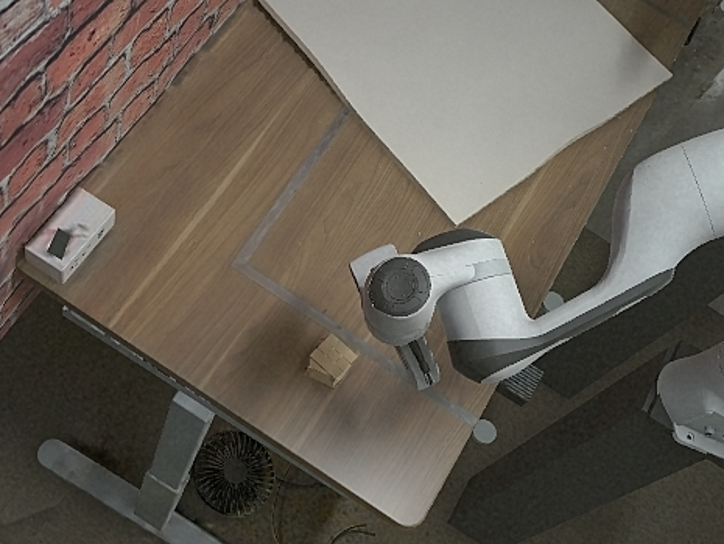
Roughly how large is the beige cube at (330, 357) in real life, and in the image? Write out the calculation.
Actual size ~ 7.5 cm
Opposite edges: (315, 381), (342, 342)
Apparent size = sqrt((342 - 315)**2 + (381 - 342)**2) = 47 px
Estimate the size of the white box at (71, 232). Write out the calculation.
Actual size ~ 14.6 cm
Opposite edges: (40, 269), (100, 199)
Apparent size = sqrt((100 - 40)**2 + (269 - 199)**2) = 92 px
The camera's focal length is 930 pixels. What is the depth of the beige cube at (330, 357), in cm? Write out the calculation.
Distance from the camera = focal length * actual size / apparent size = 930 * 7.5 / 47 = 148.4 cm
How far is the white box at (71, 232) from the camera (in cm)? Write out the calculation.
Distance from the camera = focal length * actual size / apparent size = 930 * 14.6 / 92 = 147.6 cm
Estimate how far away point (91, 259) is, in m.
1.483
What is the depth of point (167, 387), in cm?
235.6
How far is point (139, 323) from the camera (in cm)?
145.7
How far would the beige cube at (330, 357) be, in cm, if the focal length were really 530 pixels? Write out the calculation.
Distance from the camera = focal length * actual size / apparent size = 530 * 7.5 / 47 = 84.6 cm
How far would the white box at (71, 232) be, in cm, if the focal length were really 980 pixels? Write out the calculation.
Distance from the camera = focal length * actual size / apparent size = 980 * 14.6 / 92 = 155.5 cm
